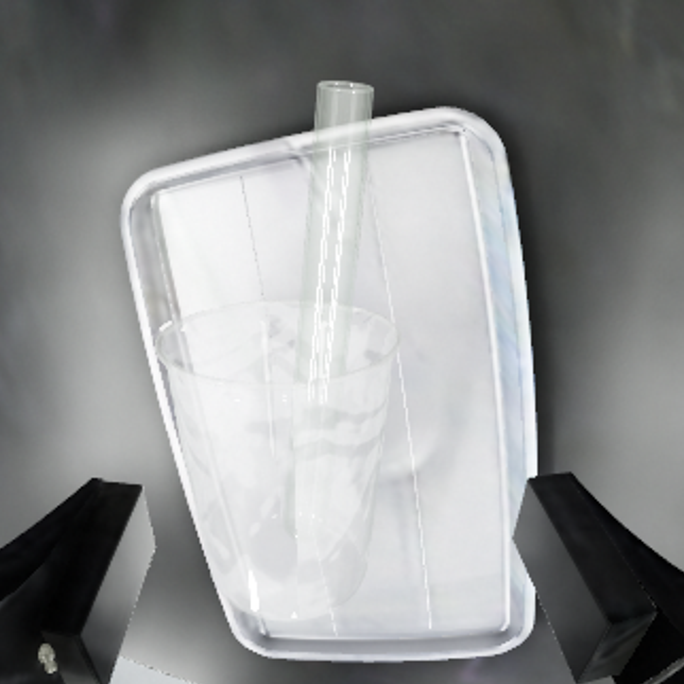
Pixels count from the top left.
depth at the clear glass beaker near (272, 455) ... 0.143 m.
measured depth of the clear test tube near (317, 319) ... 0.177 m.
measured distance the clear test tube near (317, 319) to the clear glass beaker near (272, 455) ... 0.053 m.
